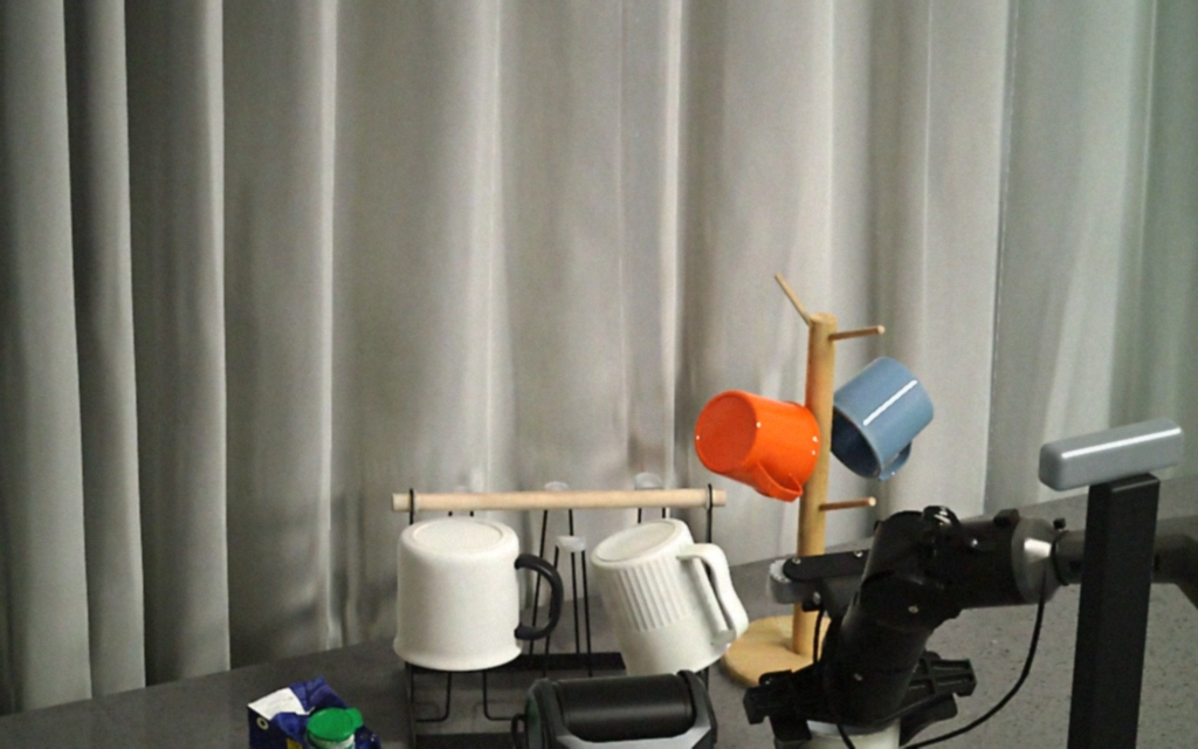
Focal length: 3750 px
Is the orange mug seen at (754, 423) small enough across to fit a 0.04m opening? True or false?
false

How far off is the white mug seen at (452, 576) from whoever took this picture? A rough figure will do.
2.7m

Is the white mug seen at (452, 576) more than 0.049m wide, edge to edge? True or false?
true

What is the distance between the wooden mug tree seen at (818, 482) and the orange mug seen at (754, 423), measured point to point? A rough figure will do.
0.1m

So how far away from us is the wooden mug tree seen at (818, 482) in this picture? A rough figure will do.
2.8m

